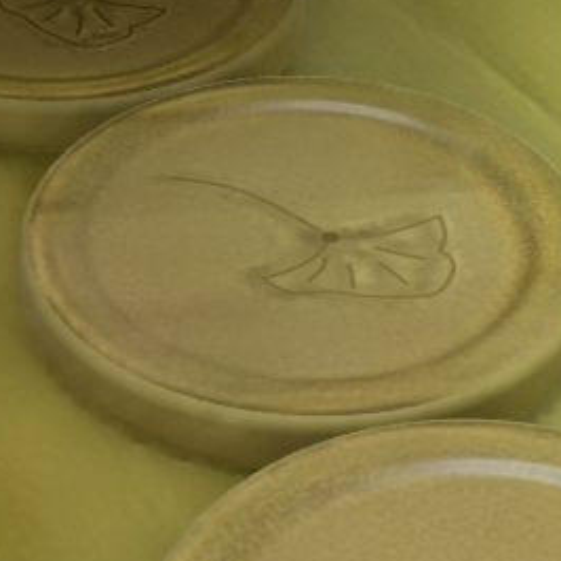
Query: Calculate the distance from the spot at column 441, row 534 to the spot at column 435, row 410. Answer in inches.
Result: 0.8 inches
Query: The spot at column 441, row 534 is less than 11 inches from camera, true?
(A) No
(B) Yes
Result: (B)
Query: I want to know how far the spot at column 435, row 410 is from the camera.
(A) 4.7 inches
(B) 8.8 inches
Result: (B)
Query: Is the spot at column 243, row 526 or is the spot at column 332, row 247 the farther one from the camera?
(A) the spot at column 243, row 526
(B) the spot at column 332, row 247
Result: (B)
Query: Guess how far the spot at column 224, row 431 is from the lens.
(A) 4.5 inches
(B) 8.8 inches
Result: (B)
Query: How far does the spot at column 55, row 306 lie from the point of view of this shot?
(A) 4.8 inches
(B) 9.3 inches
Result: (B)
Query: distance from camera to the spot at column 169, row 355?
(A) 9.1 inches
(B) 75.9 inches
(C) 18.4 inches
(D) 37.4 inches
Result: (A)
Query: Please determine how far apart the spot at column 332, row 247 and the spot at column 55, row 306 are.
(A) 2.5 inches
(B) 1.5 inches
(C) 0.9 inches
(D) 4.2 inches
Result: (B)
